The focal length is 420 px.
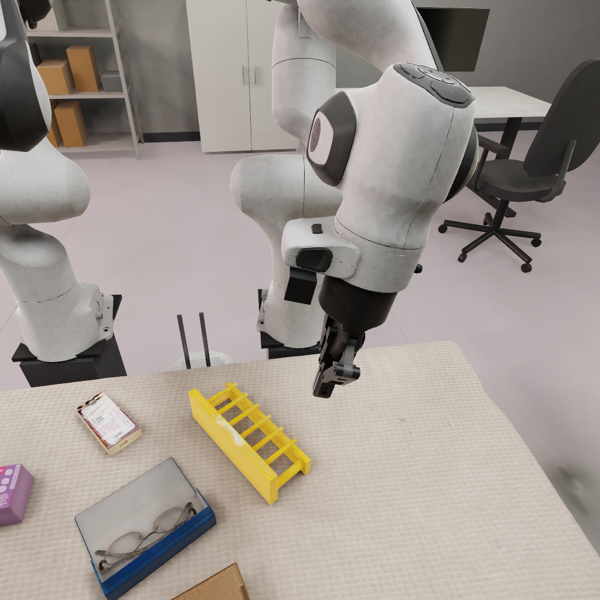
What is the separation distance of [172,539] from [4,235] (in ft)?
1.834

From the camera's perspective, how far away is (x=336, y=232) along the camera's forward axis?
383 mm

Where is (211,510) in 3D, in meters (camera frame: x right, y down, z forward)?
(-0.126, 0.298, 0.600)

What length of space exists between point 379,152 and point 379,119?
24mm

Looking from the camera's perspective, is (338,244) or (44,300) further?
(44,300)

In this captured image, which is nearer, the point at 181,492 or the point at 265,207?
the point at 181,492

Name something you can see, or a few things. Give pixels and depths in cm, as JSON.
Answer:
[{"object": "eyeglasses", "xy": [127, 542], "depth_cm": 57.7}, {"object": "open container", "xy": [145, 494], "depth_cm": 64.5}, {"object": "yellow rack", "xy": [214, 418], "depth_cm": 67.9}]

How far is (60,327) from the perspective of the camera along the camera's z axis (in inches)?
32.49

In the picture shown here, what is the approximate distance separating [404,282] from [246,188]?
16.04 inches

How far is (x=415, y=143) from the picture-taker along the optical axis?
317 mm

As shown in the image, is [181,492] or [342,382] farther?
[181,492]

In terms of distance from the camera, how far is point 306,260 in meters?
0.378

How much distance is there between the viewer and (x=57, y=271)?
30.53 inches

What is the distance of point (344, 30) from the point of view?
1.636 ft

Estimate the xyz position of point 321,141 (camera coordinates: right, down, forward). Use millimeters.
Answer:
(21, -149, 399)

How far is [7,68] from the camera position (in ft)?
1.312

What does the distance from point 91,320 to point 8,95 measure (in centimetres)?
54.3

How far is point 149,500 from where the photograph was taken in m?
0.638
